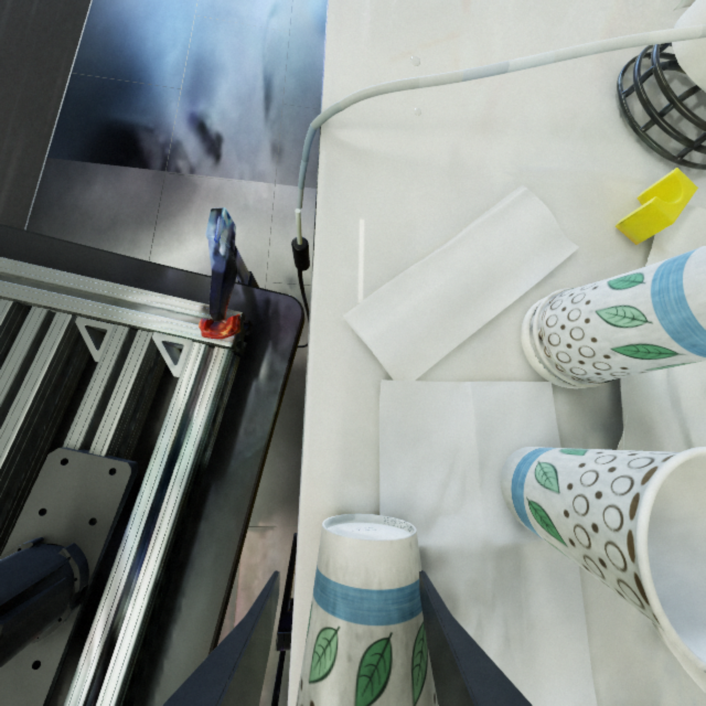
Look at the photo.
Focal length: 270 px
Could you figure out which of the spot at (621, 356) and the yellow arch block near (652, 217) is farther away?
the yellow arch block near (652, 217)
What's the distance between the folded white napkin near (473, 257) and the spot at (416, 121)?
16 centimetres
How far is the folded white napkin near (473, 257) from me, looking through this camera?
25 centimetres
